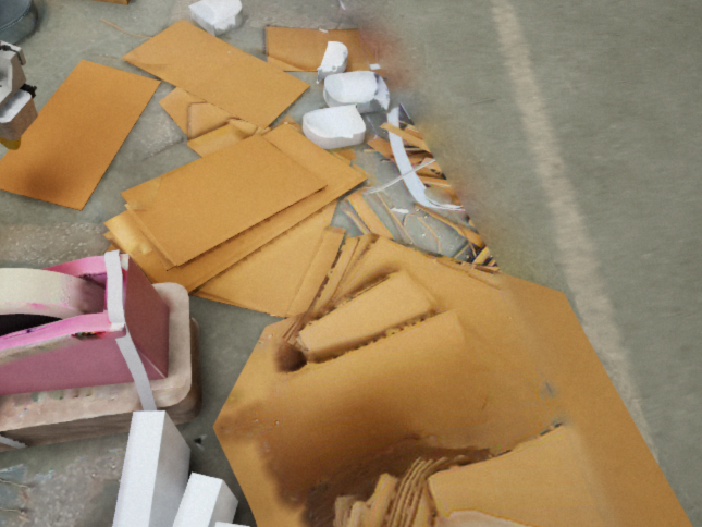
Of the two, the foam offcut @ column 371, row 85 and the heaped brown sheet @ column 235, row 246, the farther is the foam offcut.
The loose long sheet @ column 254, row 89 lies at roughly 672 millimeters from the camera.
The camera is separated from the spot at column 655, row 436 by 476 millimeters.
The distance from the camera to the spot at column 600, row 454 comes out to 374 millimeters.
